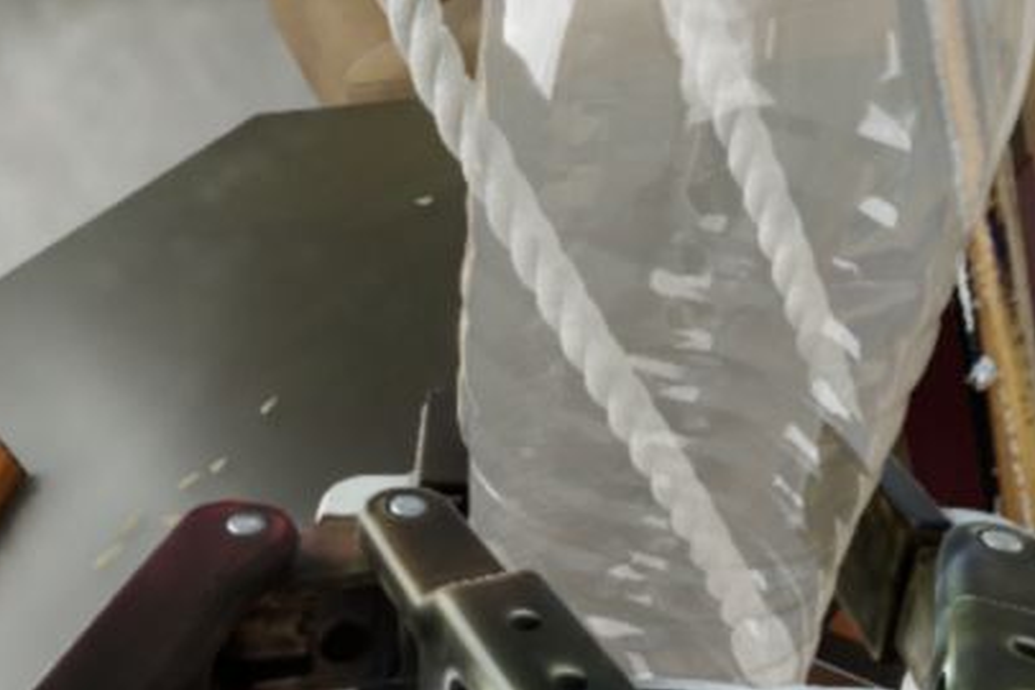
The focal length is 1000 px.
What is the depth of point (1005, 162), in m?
0.319
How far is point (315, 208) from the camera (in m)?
0.528
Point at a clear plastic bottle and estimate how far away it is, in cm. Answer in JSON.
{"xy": [704, 330], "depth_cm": 10.4}
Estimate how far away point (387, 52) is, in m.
0.852
